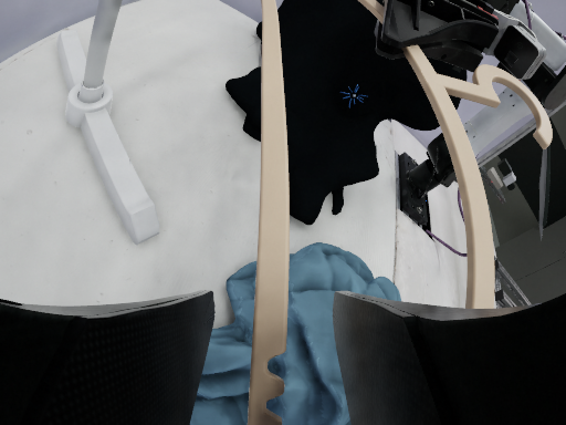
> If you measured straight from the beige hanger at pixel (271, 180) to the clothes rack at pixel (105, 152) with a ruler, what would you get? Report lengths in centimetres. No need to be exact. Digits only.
24
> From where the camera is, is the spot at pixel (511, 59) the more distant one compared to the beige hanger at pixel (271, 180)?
Yep
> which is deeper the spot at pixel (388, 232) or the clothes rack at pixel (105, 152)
spot at pixel (388, 232)
